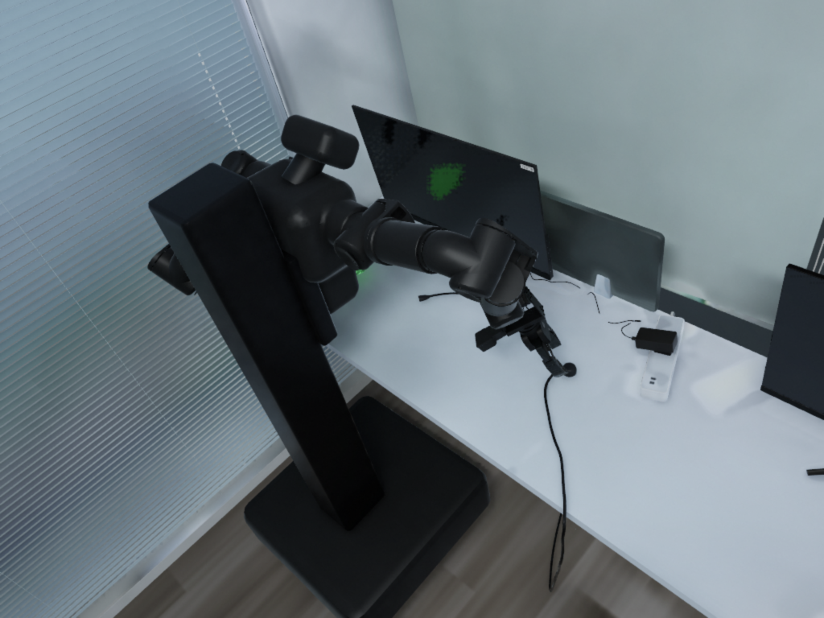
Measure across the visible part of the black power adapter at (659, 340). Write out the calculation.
Real span ≈ 9.2 cm
Edges: (636, 335), (676, 344)
Apparent span = √((676 − 636)² + (344 − 335)²) = 41 px
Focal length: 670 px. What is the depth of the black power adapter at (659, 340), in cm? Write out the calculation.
Depth = focal length × real span / apparent span = 670 × 9.2 / 41 = 150.3 cm
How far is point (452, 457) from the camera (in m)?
2.13
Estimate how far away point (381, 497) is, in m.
2.07
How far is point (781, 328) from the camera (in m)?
1.24
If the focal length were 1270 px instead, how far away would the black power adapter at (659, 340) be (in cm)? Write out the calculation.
Depth = focal length × real span / apparent span = 1270 × 9.2 / 41 = 285.0 cm
